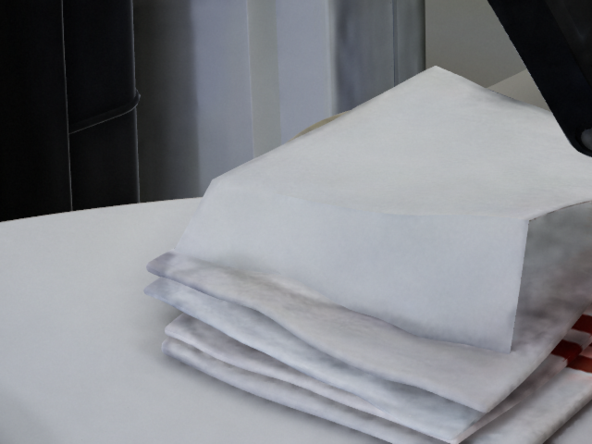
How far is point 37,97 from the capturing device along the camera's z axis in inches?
52.35

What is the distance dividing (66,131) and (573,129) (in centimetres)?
82.0

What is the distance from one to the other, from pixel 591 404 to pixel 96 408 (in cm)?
16.2

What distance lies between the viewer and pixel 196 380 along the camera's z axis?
2.912ft

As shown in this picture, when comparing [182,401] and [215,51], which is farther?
[215,51]

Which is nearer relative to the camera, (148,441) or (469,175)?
(148,441)

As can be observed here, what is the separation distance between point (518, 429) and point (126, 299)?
165 mm

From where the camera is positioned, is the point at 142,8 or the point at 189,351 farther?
the point at 142,8

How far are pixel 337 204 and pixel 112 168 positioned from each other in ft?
1.665

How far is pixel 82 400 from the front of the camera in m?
0.879

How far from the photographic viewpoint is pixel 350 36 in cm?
138.4

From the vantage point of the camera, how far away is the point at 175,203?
1.002 m

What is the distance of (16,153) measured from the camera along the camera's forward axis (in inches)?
52.44

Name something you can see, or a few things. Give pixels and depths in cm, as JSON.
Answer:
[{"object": "folded white cloth", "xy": [455, 198], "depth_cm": 89.1}]

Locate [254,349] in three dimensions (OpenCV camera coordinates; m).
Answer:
(-0.014, 0.042, 0.883)

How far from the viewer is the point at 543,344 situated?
0.861m

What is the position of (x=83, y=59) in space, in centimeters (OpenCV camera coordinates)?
(-10.8, -8.3, 136.0)

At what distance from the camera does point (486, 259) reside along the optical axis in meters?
0.860
